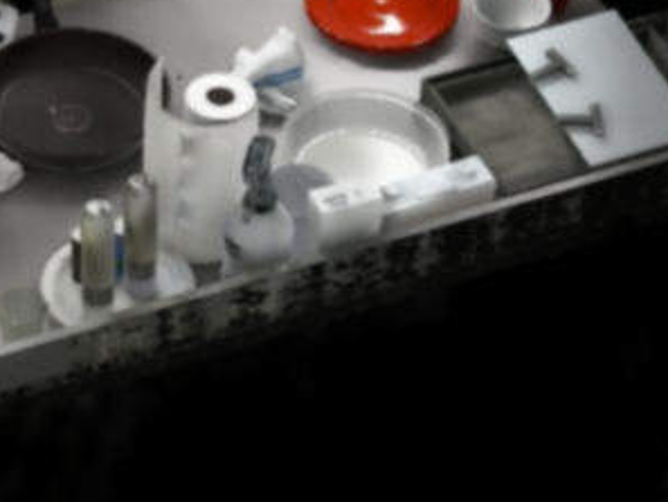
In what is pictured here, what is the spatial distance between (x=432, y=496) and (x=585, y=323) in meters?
0.422

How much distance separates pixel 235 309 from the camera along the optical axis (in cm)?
427.9

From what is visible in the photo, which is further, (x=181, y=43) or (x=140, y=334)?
(x=181, y=43)

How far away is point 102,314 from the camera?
13.977ft

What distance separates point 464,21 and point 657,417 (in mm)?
762

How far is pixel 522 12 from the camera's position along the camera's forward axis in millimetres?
4819

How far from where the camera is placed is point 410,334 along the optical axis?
15.524 ft

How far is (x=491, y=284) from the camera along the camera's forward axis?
473.9cm

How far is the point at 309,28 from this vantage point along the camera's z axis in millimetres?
4798

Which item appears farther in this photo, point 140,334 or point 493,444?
point 493,444

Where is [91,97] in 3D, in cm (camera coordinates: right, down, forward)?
(-39.0, -24.6, 463.7)

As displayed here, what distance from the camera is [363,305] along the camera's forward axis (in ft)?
14.411

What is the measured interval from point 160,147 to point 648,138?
806 millimetres

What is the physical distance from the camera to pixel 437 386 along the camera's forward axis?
485.7 centimetres

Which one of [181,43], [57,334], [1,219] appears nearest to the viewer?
[57,334]

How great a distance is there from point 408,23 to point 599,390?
2.493ft

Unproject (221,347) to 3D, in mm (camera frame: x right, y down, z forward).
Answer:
(-167, 144, 4294)
